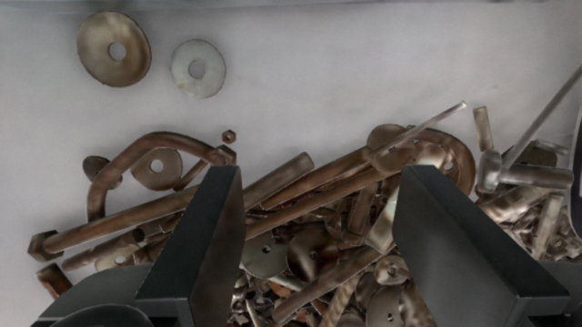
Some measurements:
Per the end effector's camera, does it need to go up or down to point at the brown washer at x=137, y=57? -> Move the hand up.
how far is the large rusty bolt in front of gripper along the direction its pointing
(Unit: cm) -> 5.2 cm more.
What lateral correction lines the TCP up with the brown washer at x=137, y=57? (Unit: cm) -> About 8.1 cm to the left.
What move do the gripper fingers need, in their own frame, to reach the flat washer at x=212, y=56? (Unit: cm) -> 4.5 cm to the left, 2.6 cm up and 8.4 cm forward, relative to the hand.
